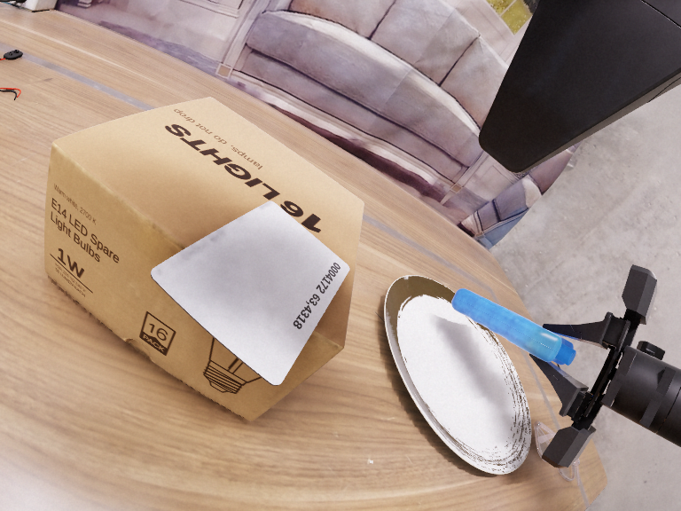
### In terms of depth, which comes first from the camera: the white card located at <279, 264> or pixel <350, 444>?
white card located at <279, 264>

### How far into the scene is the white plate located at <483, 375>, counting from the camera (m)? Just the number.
0.356

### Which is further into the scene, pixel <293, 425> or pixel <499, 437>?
pixel <499, 437>

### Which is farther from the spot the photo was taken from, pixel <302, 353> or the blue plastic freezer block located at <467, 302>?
blue plastic freezer block located at <467, 302>

